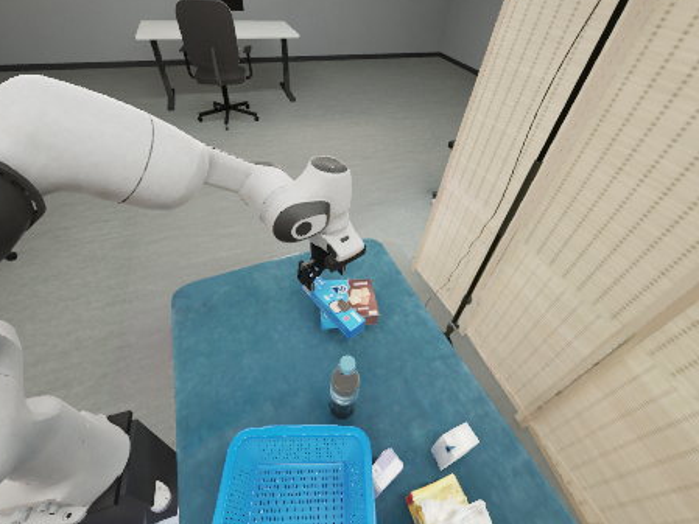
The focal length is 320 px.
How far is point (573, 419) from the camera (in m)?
1.150
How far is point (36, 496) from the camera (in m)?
0.535
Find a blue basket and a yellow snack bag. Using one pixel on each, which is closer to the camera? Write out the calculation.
Blue basket: pixel (246, 448), depth ≈ 62.4 cm
Yellow snack bag: pixel (450, 498), depth ≈ 56.0 cm
Depths: 56.0 < 62.4
Closer: yellow snack bag
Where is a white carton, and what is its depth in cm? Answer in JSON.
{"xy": [447, 443], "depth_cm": 62.4}
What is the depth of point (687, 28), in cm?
69.5
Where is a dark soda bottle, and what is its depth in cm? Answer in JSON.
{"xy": [344, 405], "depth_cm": 66.4}
